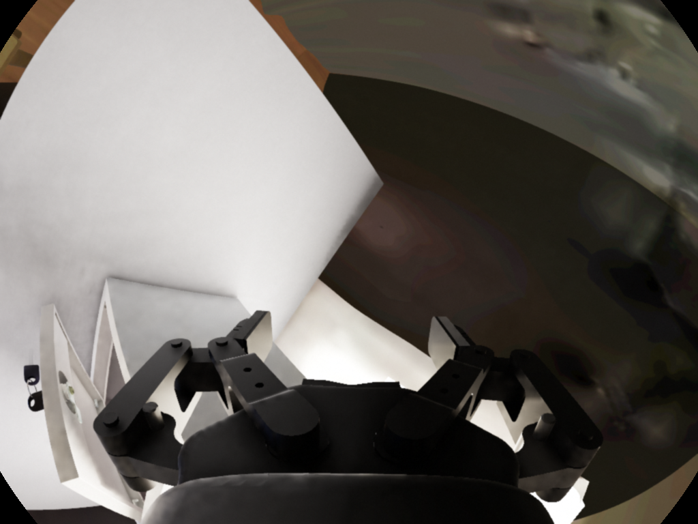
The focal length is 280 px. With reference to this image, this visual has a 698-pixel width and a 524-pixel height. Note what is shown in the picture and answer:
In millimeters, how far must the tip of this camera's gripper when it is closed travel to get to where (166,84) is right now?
297

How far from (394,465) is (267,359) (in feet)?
1.07

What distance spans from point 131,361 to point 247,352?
184 mm

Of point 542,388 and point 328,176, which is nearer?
point 542,388

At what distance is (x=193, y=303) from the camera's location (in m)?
0.35

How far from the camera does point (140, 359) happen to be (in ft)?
0.65

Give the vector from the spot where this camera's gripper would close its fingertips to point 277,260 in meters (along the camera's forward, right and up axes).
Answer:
(0.329, -0.127, 0.037)

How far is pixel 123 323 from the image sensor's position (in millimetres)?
219

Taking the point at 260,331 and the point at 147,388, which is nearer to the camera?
the point at 147,388

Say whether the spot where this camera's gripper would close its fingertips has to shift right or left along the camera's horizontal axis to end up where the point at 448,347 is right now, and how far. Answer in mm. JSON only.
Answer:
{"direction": "right", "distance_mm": 42}

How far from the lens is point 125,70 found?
16.5 centimetres

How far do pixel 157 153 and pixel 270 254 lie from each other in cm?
25.5

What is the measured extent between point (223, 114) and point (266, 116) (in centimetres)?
6.0

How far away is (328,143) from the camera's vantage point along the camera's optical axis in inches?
16.57

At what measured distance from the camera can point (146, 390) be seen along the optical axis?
0.204 feet

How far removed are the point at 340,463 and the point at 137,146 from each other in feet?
1.07

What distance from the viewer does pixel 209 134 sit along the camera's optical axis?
0.28 meters

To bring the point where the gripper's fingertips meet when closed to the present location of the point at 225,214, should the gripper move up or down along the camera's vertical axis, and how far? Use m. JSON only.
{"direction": "up", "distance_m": 0.100}

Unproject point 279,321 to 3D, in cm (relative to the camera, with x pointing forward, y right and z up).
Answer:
(57.4, -14.8, -12.5)

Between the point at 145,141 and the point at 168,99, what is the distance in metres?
0.05

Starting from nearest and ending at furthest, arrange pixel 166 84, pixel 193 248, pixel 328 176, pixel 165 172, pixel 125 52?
pixel 125 52
pixel 166 84
pixel 165 172
pixel 193 248
pixel 328 176

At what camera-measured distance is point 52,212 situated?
0.17 m

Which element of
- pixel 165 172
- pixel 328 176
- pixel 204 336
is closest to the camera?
pixel 165 172

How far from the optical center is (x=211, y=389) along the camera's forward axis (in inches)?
3.72

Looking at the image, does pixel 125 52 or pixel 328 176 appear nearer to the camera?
pixel 125 52

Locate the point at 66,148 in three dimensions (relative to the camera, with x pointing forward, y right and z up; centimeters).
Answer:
(15.8, -27.8, 11.2)

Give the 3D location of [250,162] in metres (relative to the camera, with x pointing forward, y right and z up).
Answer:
(0.341, -0.131, 0.133)
